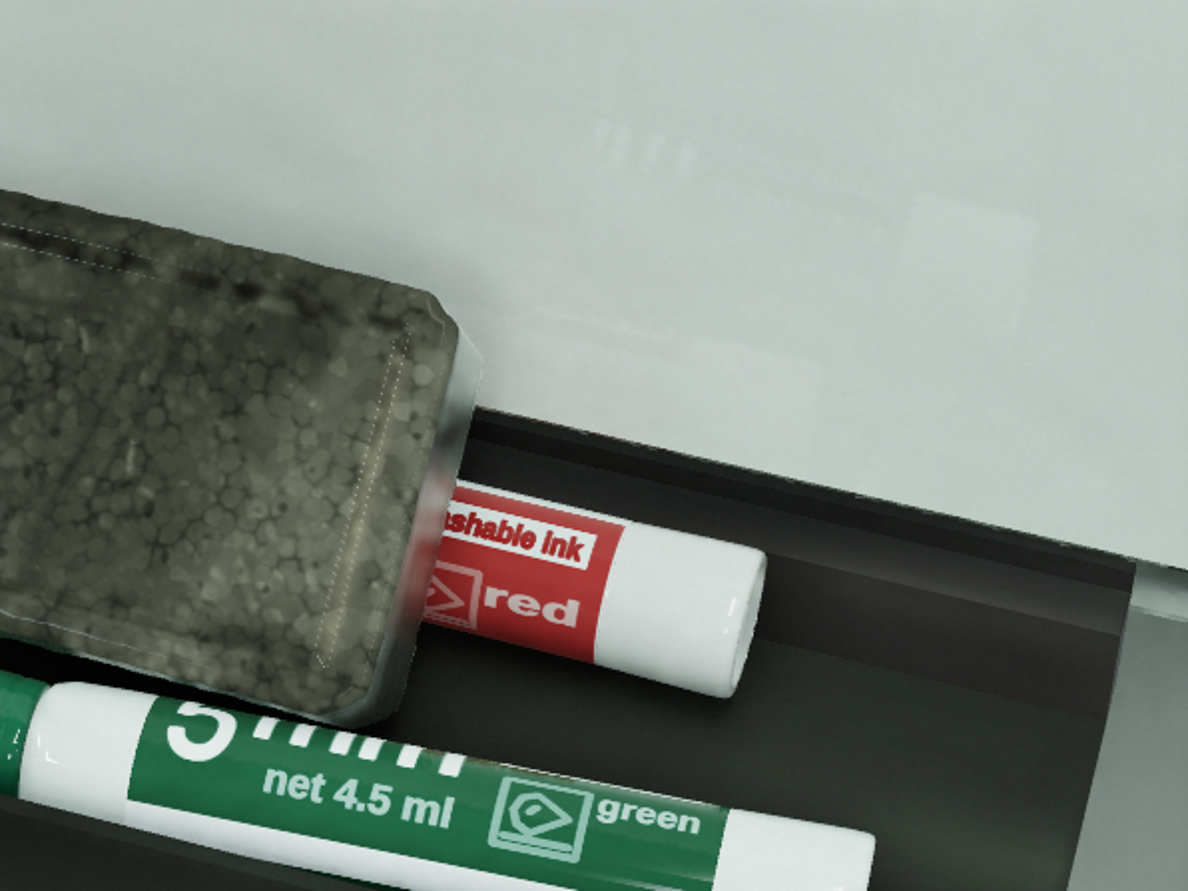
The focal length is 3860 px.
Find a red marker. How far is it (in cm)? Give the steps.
Pixel: (503, 557)
Opposite edges: (579, 659), (613, 516)
Size in the image = √((613 − 579)² + (659 − 516)²) = 147 px
Physical size ≈ 1.7 cm
Depth = focal length × physical size / size in the image = 3860 × 1.7 / 147 = 44.6 cm
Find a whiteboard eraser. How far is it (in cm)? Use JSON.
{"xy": [317, 401], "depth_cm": 43.3}
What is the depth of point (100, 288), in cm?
43.8
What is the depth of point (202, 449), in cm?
43.5
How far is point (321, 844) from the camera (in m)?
0.423
